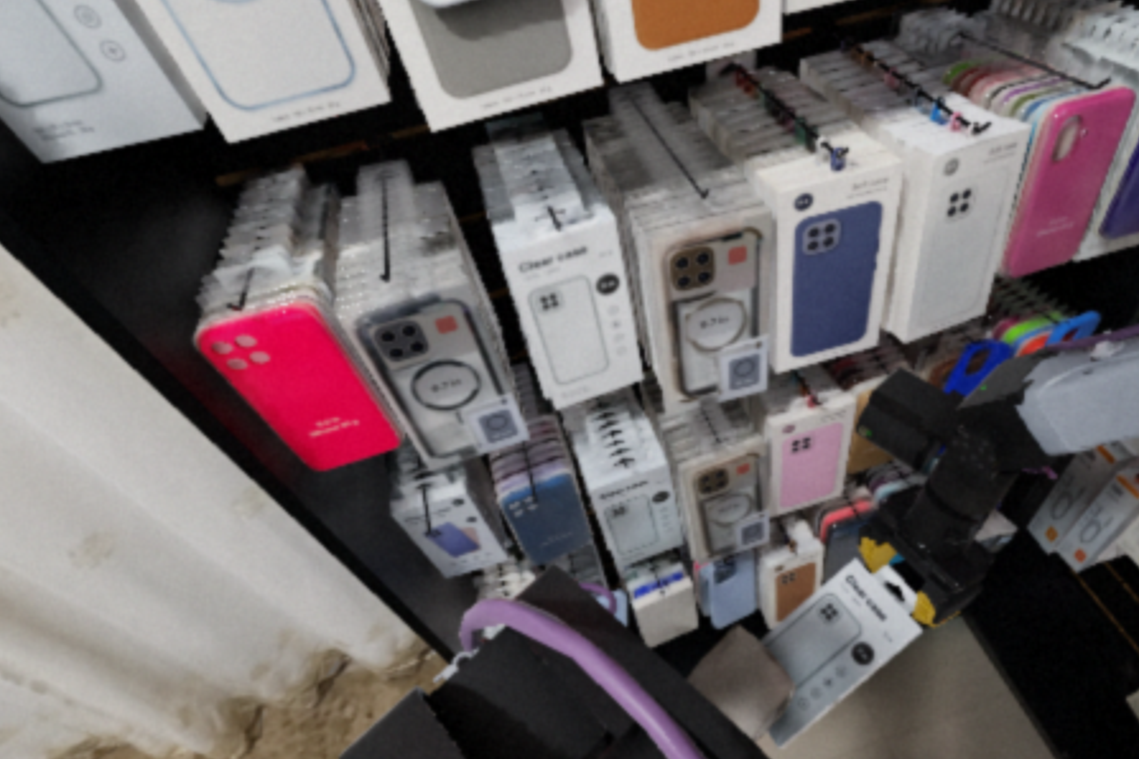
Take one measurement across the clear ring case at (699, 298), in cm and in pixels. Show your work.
Physical size: about 10.0 cm
Edge pixels: (652, 304), (769, 290)
Apparent size = sqrt((769 - 652)^2 + (304 - 290)^2) = 118 px
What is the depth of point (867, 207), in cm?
50.5
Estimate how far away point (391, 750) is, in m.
0.20
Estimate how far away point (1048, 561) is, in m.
1.28
